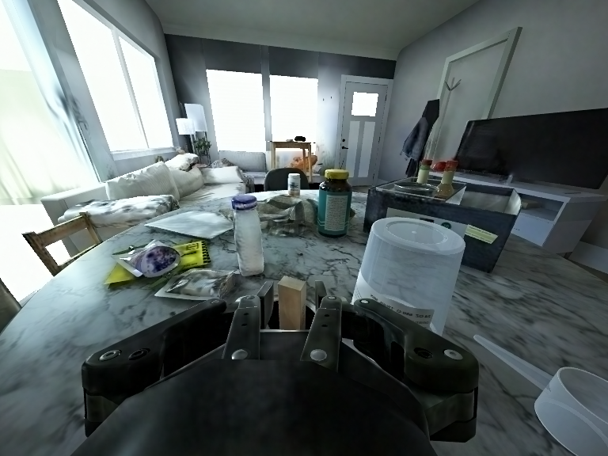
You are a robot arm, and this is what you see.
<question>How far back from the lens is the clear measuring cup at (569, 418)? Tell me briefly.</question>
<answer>About 15.3 cm.</answer>
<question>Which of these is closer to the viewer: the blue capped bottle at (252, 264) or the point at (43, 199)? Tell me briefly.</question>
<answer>The blue capped bottle at (252, 264), it seems.</answer>
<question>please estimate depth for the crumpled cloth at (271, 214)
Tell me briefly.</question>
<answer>Maybe 55.1 cm.</answer>
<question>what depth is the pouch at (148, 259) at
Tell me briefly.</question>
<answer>Roughly 33.5 cm.</answer>
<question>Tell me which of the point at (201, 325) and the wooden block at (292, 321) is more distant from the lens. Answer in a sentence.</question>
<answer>The wooden block at (292, 321) is farther.</answer>
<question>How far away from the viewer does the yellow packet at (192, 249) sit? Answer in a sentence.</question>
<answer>The yellow packet at (192, 249) sits about 42.5 cm away.</answer>
